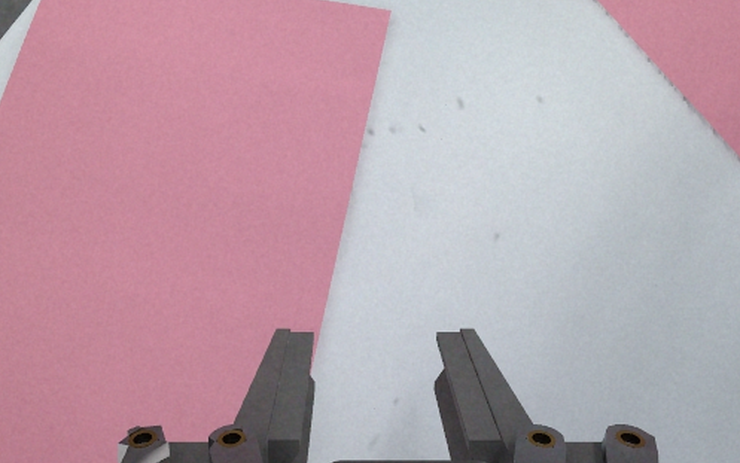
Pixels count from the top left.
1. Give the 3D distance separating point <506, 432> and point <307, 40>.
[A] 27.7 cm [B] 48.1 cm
[A] 27.7 cm
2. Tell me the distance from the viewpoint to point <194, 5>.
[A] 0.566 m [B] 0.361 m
[B] 0.361 m
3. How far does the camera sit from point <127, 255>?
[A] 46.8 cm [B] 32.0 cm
[B] 32.0 cm
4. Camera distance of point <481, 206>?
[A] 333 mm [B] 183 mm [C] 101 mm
[A] 333 mm
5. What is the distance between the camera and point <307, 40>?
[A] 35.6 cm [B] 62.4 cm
[A] 35.6 cm
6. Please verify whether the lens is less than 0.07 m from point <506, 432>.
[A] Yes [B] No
[B] No
